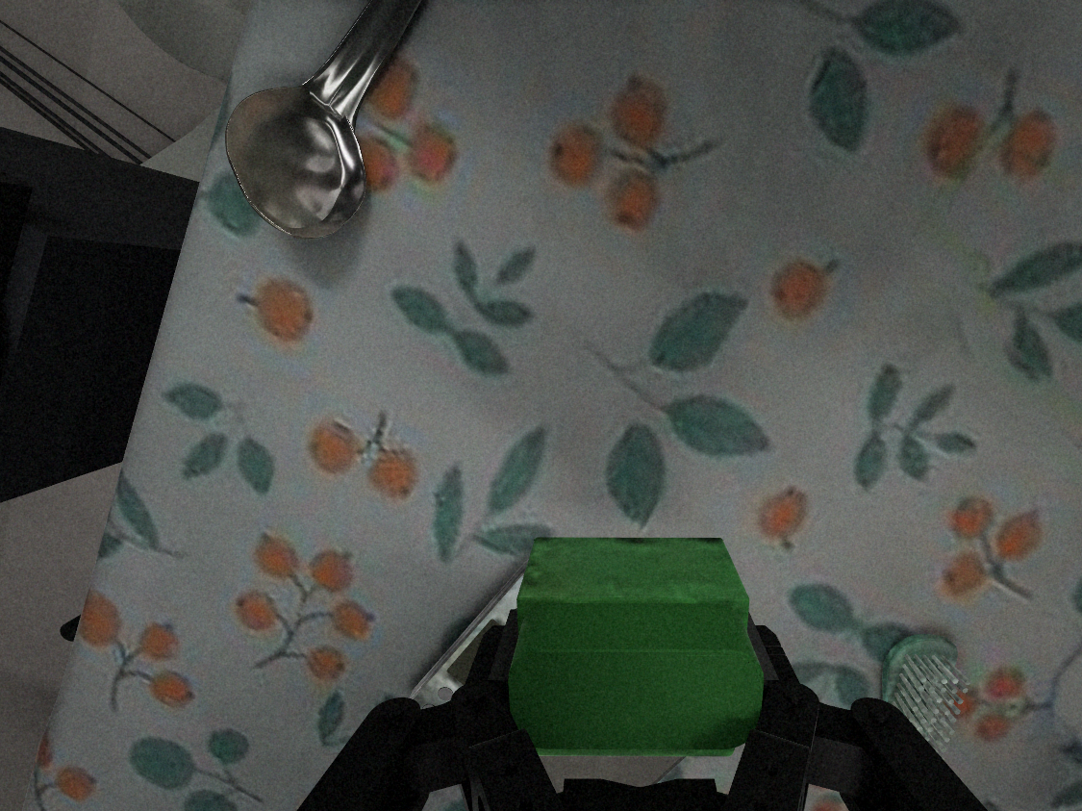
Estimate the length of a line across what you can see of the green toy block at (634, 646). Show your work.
True size ≈ 5.6 cm
Edge pixels: (516, 646), (753, 647)
Apparent size = √((753 - 516)² + (647 - 646)²) = 237 px
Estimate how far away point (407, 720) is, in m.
0.129
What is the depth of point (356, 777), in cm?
11.4
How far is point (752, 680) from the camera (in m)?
0.131
